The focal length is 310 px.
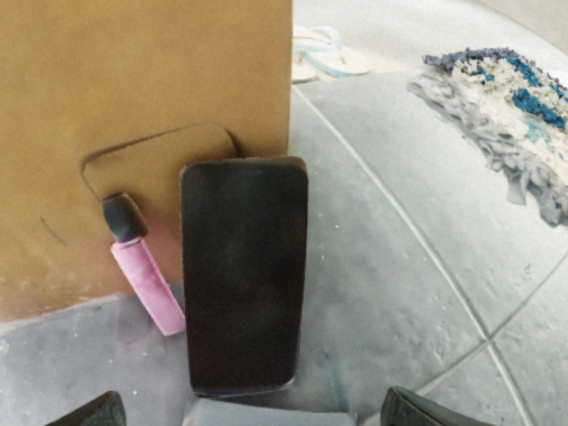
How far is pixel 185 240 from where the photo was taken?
0.15 metres

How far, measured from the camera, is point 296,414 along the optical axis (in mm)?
167

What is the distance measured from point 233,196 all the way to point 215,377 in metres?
0.11

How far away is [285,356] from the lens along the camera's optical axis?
0.18 meters

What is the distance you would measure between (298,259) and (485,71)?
627mm

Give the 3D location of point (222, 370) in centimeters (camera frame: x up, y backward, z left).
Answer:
(-9.7, -17.4, 3.5)

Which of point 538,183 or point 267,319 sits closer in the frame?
point 267,319

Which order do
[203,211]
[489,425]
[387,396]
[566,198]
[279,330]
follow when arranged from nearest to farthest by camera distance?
[489,425], [387,396], [203,211], [279,330], [566,198]

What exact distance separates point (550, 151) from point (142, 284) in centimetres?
56.9

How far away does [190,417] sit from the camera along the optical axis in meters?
0.16

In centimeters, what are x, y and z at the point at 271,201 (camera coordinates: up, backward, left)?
(0.6, -16.3, 0.6)

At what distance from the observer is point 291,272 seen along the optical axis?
173mm

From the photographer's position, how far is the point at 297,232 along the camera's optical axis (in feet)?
0.56

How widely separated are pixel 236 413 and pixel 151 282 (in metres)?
0.10

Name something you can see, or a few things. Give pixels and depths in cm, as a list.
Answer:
- black phone (219, 249): 16.0 cm
- shaggy grey fabric (543, 111): 42.2 cm
- pink stick (121, 205): 14.5 cm

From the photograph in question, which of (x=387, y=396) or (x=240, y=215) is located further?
(x=240, y=215)

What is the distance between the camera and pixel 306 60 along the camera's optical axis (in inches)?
21.88

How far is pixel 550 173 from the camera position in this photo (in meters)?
0.34
